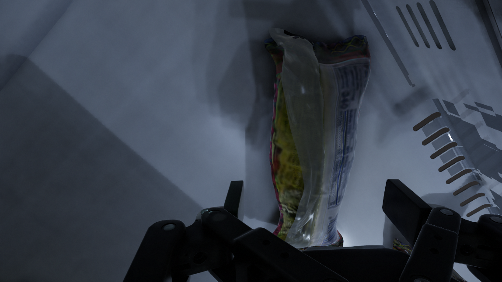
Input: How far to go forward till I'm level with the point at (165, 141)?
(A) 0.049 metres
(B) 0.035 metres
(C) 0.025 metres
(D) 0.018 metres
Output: B
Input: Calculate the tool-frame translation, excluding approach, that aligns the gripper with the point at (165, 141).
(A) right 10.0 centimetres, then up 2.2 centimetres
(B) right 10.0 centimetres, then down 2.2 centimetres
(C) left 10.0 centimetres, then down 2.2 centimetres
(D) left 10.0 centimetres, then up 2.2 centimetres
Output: D
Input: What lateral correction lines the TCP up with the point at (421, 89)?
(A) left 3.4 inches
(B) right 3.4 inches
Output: B
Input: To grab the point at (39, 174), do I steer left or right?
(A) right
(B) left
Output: B
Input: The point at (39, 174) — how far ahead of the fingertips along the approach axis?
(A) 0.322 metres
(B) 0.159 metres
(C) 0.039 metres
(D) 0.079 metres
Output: C
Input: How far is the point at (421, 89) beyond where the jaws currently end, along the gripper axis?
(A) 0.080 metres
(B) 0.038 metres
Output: B
